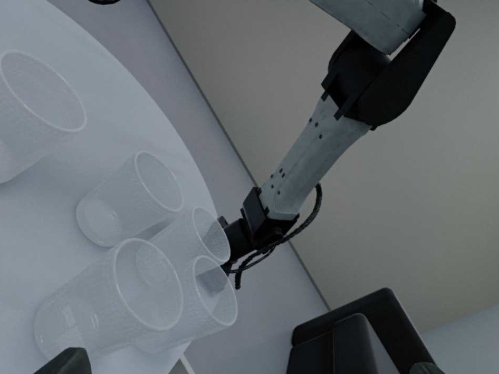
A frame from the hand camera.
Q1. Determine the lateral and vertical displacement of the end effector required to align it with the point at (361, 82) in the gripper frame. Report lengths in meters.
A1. right 0.119 meters; up 0.030 meters

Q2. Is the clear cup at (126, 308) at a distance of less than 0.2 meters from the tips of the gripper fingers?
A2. yes

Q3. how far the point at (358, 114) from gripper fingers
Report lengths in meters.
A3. 0.356 meters

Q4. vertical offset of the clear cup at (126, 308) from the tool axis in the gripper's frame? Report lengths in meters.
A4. down 0.087 meters

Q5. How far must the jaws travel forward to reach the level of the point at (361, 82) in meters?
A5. 0.331 meters

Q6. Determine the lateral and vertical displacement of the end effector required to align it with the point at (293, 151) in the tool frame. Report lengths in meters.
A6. right 0.060 meters; down 0.071 meters

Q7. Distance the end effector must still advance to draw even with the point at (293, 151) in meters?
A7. 0.392 meters

